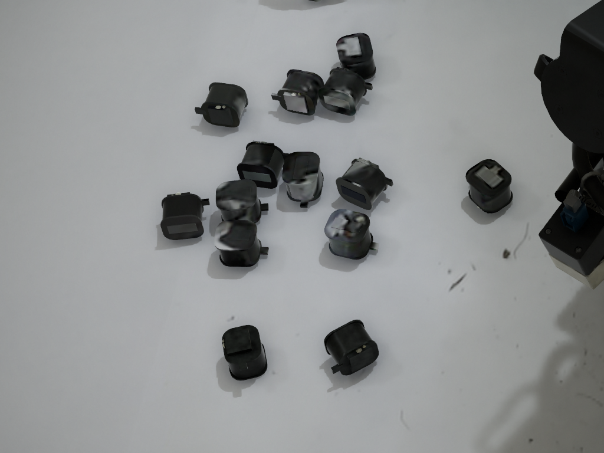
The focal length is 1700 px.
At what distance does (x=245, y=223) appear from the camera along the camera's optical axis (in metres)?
1.15

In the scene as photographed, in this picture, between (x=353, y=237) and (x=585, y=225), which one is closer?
(x=585, y=225)

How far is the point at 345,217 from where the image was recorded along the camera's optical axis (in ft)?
3.74

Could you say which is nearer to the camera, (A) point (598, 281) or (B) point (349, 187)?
(A) point (598, 281)

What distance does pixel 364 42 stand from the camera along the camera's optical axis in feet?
4.04

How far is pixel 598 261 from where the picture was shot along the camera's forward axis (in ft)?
3.14

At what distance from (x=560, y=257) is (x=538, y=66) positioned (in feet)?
0.38

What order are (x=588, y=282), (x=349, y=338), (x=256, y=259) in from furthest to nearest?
1. (x=256, y=259)
2. (x=349, y=338)
3. (x=588, y=282)

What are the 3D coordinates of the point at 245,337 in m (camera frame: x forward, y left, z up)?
(1.093, 0.036, -0.071)

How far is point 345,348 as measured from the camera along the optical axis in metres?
1.07

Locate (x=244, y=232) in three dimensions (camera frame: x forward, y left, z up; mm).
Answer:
(1144, 39, -4)

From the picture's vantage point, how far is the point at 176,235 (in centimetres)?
117.6

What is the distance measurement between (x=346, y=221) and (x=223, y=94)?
15.3 cm

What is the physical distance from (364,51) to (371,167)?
110mm

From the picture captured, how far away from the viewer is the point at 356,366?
3.547 feet

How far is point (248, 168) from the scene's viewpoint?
3.877 feet
